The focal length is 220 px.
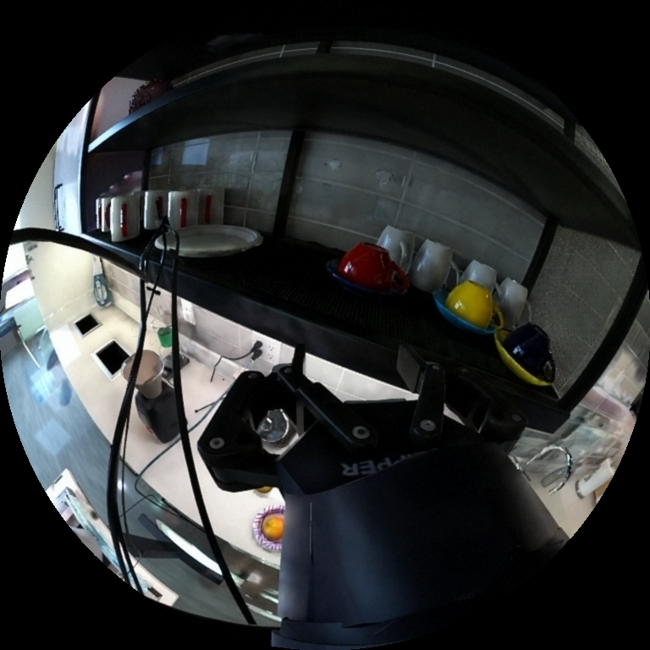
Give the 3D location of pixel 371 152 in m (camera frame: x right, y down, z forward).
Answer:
(0.104, -0.388, 0.395)

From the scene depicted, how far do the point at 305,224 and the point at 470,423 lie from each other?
0.544 metres

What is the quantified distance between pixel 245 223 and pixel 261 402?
0.604 metres

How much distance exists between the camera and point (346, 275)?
1.074ft

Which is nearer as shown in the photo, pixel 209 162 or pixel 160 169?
pixel 209 162

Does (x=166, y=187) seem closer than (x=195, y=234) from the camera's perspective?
No

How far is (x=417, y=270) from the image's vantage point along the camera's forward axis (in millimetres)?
421

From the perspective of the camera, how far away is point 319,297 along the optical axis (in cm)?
30.0

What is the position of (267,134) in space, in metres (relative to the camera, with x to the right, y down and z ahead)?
(-0.150, -0.500, 0.428)

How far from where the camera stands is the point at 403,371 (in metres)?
0.154

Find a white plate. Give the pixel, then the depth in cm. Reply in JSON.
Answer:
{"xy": [222, 234], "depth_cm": 45.8}

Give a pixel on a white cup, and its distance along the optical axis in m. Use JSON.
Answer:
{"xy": [431, 263], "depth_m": 0.398}

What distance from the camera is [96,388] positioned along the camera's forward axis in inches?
24.35

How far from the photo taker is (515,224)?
0.353 metres

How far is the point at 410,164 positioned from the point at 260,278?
1.344 ft

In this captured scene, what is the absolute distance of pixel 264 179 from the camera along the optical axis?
1.627 ft

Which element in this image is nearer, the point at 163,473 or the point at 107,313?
the point at 163,473

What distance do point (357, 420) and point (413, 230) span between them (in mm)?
493

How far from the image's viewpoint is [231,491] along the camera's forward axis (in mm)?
67
